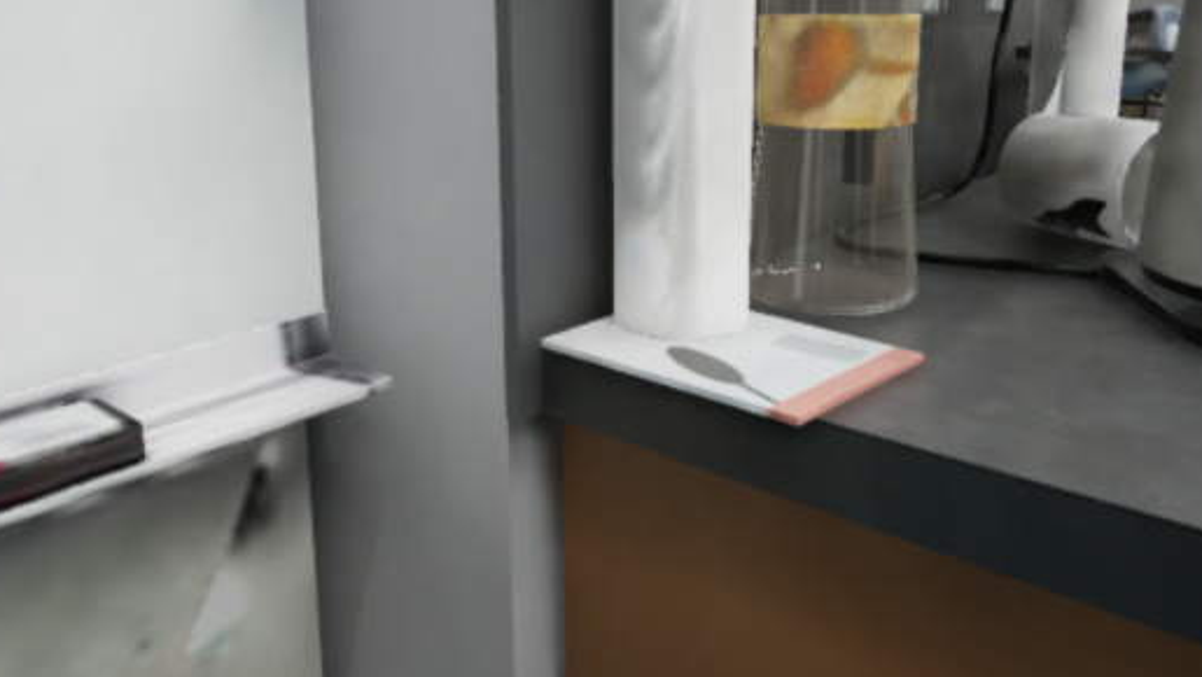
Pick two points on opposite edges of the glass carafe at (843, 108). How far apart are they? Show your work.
Real span: about 8.3 cm
Opposite edges: (756, 106), (914, 110)
Apparent span = sqrt((914 - 756)^2 + (110 - 106)^2) = 158 px
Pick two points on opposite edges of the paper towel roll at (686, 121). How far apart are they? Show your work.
Real span: about 6.5 cm
Opposite edges: (614, 121), (750, 121)
Apparent span = 750 - 614 = 136 px
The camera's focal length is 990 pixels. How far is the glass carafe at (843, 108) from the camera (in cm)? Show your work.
Depth = focal length * real span / apparent span = 990 * 8.3 / 158 = 52.0 cm
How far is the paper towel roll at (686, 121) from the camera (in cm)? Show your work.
Depth = focal length * real span / apparent span = 990 * 6.5 / 136 = 47.3 cm
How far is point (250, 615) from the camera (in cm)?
58.7
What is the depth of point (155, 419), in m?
0.490
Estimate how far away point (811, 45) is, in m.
0.509
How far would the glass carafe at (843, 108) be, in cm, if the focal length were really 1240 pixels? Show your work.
Depth = focal length * real span / apparent span = 1240 * 8.3 / 158 = 65.1 cm
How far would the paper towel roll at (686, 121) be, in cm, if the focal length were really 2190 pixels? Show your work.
Depth = focal length * real span / apparent span = 2190 * 6.5 / 136 = 104.7 cm
